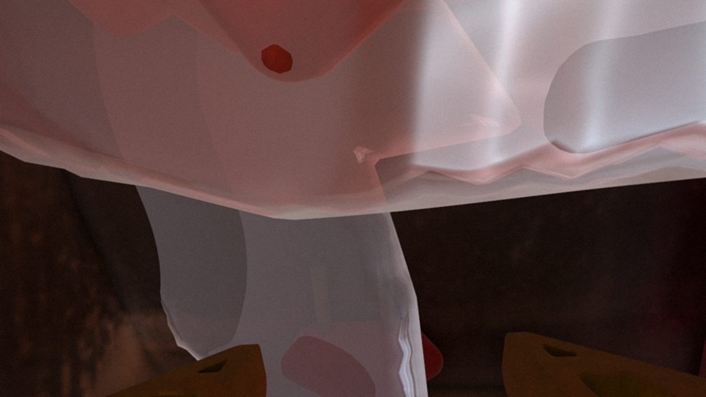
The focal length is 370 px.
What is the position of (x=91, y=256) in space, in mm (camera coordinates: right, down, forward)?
(-64, 14, 92)

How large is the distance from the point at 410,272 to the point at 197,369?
0.168 feet

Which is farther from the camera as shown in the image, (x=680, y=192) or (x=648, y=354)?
(x=648, y=354)

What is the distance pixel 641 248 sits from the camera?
87mm

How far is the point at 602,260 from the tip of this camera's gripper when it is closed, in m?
0.06

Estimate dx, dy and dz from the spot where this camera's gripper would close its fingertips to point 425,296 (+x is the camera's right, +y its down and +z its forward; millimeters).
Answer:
(12, -11, 7)

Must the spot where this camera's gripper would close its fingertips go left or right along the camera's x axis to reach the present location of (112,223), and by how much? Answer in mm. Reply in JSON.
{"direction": "left", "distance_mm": 65}

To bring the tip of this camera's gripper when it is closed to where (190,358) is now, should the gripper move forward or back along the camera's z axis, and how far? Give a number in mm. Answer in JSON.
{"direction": "forward", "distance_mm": 22}

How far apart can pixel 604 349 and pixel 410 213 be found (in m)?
0.07

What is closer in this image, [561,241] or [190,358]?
[561,241]

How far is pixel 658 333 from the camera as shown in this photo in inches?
3.86

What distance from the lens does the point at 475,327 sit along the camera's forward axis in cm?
10.0

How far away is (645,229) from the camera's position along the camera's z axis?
0.09m

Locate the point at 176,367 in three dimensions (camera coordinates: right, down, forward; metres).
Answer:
(-0.053, 0.051, 0.112)

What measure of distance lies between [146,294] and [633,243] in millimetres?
122

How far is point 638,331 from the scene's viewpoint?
9.8cm

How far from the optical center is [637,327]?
0.320 ft

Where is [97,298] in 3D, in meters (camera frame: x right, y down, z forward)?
(-0.064, 0.025, 0.093)

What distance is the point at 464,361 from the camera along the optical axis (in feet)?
0.35

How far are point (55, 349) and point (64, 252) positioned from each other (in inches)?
0.82

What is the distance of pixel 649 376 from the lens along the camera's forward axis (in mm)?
62

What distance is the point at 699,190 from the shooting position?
0.08 metres

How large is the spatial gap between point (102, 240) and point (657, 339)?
14.6 centimetres

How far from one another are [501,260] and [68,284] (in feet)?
0.33
